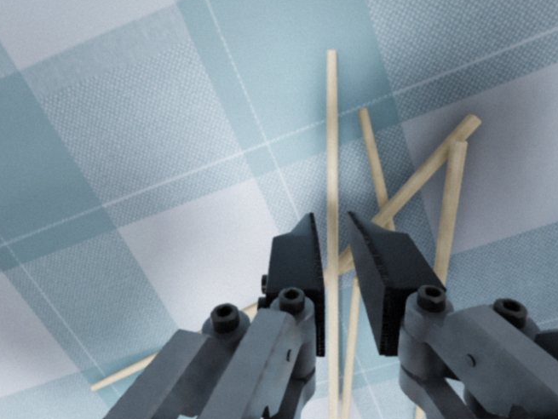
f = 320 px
[request] Next, the distance between the spot at pixel (440,224) and the wooden chopstick located at (333,167).
[reply] 5.8 centimetres
[request] Is the wooden chopstick located at (333,167) more than 7 centimetres from where the picture was taken?
[reply] yep
[request] What's the camera depth reading for the spot at pixel (303,243)?
[reply] 9.2 centimetres
[request] distance from camera to the spot at pixel (152,384)?
[reply] 4.3 centimetres
[request] Work out how far the spot at pixel (440,224) is from the camera's viewpoint.
[reply] 14.8 centimetres
[request] please estimate depth for the spot at pixel (288,352)
[reply] 5.4 centimetres
[request] Let me know the depth of the spot at pixel (386,238).
[reply] 9.1 centimetres
